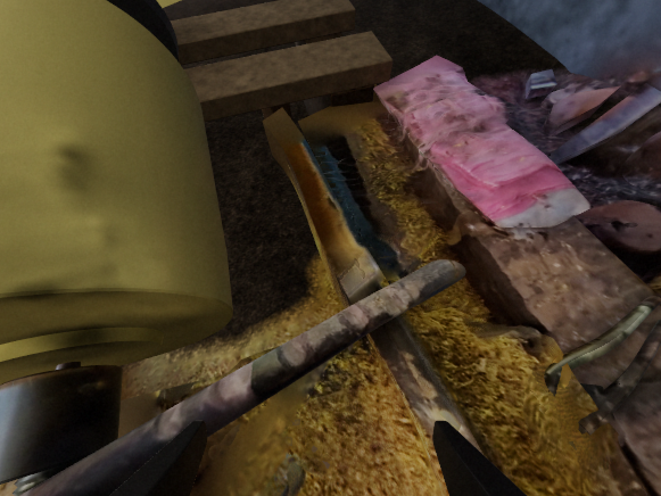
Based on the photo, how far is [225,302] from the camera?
0.29 meters

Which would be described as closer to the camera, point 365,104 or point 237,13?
point 365,104

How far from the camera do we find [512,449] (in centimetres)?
25.6

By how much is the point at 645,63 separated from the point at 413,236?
4.476ft

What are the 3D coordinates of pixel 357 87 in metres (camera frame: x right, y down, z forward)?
(0.069, -0.408, 0.648)

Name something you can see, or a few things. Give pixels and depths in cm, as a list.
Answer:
- pink cloth (502,157): 43.4 cm

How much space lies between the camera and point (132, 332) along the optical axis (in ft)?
0.82

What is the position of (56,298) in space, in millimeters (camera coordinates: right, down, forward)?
(-192, 36, 167)

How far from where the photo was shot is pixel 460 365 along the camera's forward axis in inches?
11.56

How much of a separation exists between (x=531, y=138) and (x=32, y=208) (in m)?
1.39

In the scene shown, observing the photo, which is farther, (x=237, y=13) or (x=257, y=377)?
(x=237, y=13)

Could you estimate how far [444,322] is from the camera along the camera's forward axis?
0.32 m

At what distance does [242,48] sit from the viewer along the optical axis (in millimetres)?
740

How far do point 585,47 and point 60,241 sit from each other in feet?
5.95

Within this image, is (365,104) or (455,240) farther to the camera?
(365,104)

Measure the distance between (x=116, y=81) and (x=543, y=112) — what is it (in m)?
1.53

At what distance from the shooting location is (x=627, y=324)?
1.055ft

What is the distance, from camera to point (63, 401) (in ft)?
0.68
